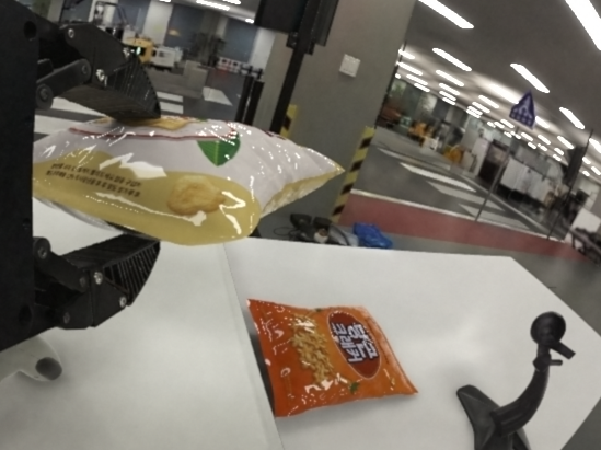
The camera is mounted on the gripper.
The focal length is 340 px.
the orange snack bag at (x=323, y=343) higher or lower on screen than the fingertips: Lower.
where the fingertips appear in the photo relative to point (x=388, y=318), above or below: Above.
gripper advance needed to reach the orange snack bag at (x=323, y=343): 0.185 metres.
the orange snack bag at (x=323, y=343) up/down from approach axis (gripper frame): Down by 0.188 metres.
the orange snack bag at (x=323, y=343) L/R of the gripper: Right.
